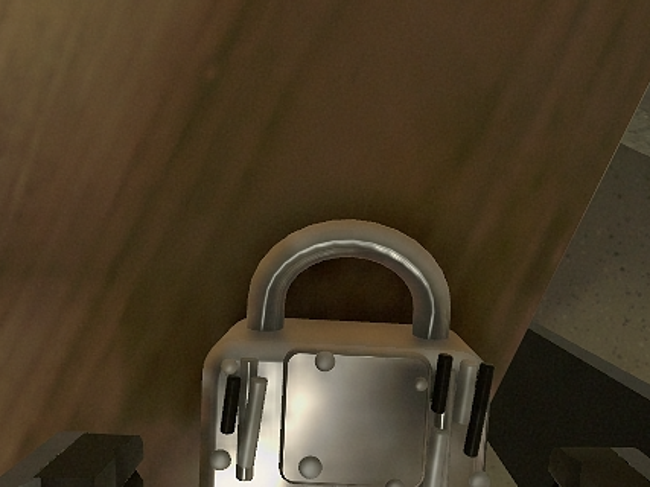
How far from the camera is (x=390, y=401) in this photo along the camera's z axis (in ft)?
0.256

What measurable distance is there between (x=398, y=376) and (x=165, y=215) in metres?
0.059

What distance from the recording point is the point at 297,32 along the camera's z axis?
9.6cm

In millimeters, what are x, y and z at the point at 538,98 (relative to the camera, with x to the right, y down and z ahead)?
(45, -31, 96)

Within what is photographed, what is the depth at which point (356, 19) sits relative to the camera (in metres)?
0.096

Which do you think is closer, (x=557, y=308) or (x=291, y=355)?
(x=291, y=355)

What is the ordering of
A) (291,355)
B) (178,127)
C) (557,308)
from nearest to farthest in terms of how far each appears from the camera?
(291,355) < (178,127) < (557,308)

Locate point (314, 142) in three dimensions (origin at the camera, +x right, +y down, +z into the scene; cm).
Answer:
(-0.2, -2.2, 9.7)

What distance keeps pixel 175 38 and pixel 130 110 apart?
0.018 metres

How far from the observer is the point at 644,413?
0.335 meters

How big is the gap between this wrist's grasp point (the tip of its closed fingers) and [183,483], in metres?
0.039

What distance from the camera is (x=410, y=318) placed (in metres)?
0.099

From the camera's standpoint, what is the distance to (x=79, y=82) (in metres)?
0.098

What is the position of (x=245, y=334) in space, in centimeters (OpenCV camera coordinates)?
(-1.4, 1.6, 8.3)

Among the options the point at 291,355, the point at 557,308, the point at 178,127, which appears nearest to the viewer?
the point at 291,355

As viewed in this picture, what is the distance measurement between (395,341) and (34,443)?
0.085m

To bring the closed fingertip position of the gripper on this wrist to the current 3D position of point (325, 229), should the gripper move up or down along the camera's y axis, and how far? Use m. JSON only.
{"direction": "up", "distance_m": 0.047}

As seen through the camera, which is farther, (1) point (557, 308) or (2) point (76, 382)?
(1) point (557, 308)

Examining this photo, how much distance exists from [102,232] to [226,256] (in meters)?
0.027

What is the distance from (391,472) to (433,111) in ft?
0.233

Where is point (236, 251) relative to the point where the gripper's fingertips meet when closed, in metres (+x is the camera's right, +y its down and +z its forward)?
(-0.023, -0.043, 0.010)

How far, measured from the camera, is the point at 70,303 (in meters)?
0.101

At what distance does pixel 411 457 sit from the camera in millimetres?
79

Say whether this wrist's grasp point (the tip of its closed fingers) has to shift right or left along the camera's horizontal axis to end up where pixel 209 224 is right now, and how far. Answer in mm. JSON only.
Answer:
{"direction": "left", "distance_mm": 29}

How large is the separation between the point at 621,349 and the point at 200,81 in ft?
3.709

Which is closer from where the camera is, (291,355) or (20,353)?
(291,355)

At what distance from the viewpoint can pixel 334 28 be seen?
0.096 metres
